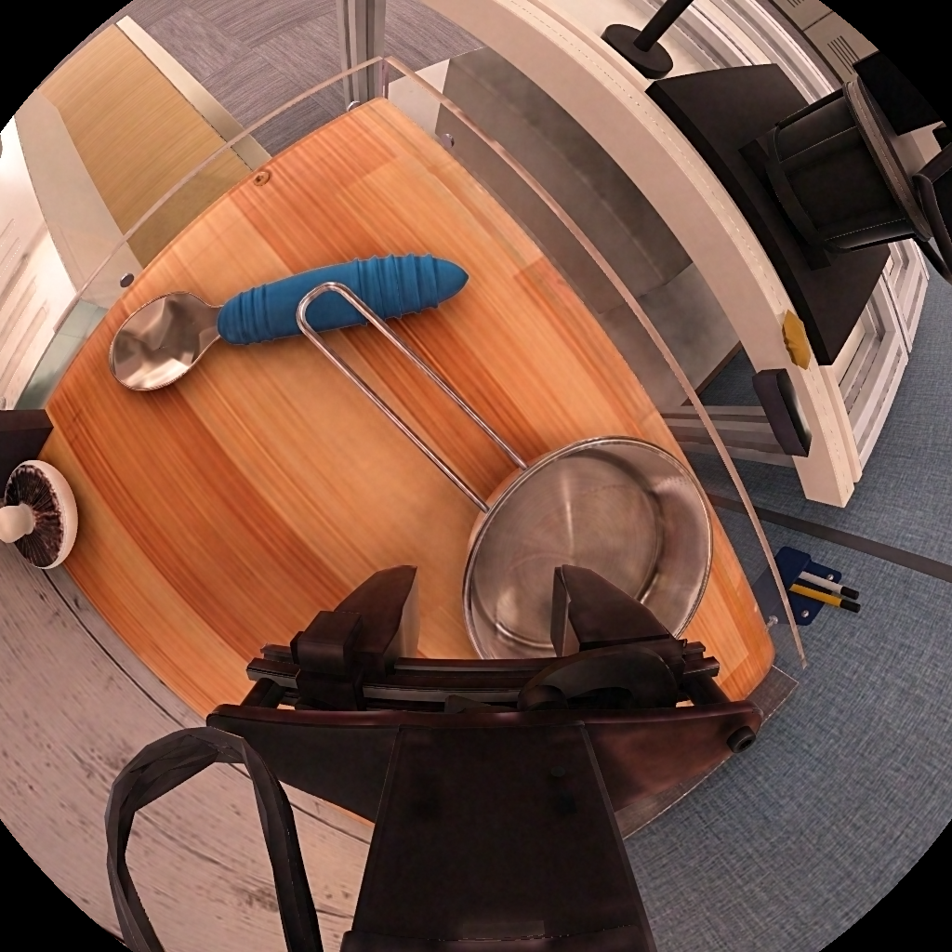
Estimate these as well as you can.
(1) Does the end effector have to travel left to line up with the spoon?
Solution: yep
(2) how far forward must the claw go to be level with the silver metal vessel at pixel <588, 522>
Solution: Estimated 4.4 centimetres.
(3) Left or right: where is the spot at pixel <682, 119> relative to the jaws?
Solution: Looks like right.
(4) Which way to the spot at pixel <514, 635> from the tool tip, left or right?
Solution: Right, judging by the image.
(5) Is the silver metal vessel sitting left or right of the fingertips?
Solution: The answer is right.
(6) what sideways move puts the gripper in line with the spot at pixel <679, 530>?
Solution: Close to 8.3 centimetres right.
